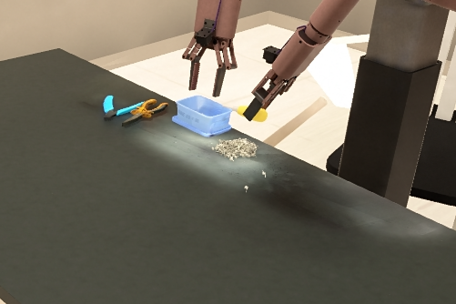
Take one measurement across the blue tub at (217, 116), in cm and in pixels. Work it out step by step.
Actual span ≈ 12.1 cm
Opposite edges: (175, 101), (228, 124)
Apparent span = √((228 - 175)² + (124 - 101)²) = 58 px
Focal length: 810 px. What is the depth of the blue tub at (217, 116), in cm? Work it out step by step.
Distance from the camera = focal length × actual span / apparent span = 810 × 12.1 / 58 = 169.0 cm
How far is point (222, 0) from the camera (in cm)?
157.4
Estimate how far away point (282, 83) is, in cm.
143.6
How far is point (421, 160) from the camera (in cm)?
245.3
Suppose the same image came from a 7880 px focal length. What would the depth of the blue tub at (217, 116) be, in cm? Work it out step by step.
Distance from the camera = focal length × actual span / apparent span = 7880 × 12.1 / 58 = 1643.9 cm
